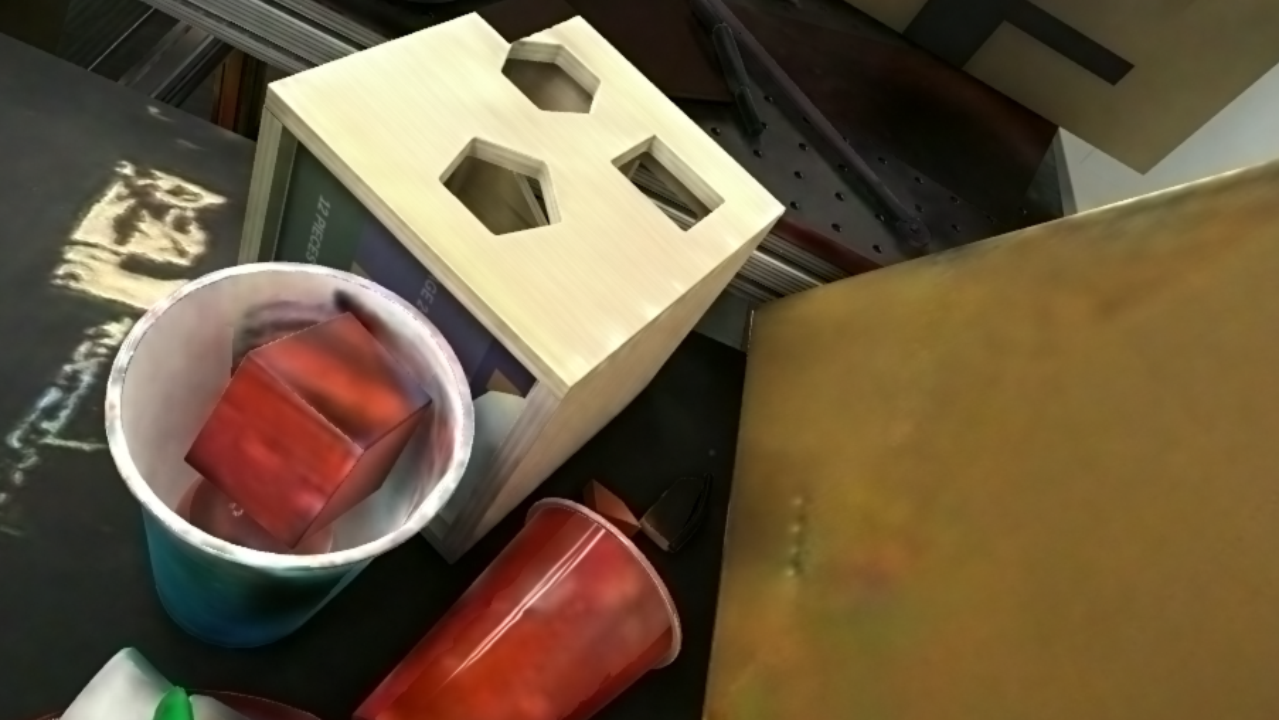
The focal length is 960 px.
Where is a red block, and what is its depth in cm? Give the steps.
Pixel: (317, 434)
Edges: (240, 507), (378, 343)
Apparent span = √((378 - 240)² + (507 - 343)²) = 214 px
Real span ≈ 6.2 cm
Depth = focal length · real span / apparent span = 960 · 6.2 / 214 = 27.8 cm
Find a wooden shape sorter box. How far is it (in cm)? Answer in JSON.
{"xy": [350, 132], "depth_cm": 30.9}
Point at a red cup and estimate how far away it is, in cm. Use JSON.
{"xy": [459, 696], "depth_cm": 29.8}
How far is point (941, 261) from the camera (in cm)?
46.2
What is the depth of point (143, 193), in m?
0.426
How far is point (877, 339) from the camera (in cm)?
44.7
